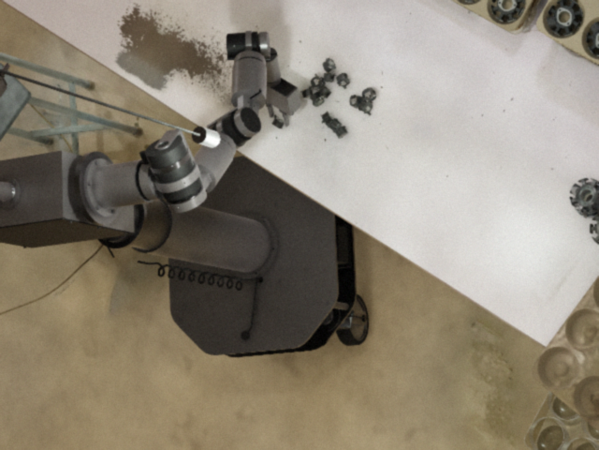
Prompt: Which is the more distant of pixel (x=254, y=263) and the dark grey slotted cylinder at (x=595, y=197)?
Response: pixel (x=254, y=263)

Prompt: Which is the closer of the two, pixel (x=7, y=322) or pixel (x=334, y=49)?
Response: pixel (x=334, y=49)

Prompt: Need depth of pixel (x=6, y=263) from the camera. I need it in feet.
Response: 19.4

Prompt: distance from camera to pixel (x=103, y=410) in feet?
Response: 18.5

